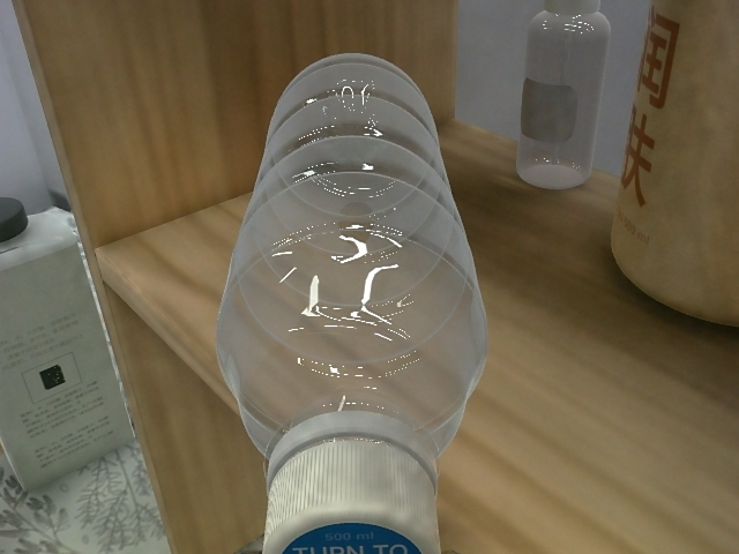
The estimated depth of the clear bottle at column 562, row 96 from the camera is 0.285m.
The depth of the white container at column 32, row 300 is 0.403m.
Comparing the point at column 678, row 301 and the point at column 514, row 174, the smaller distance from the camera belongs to the point at column 678, row 301.
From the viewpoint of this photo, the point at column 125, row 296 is 0.271m away.
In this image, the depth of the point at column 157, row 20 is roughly 0.262m.
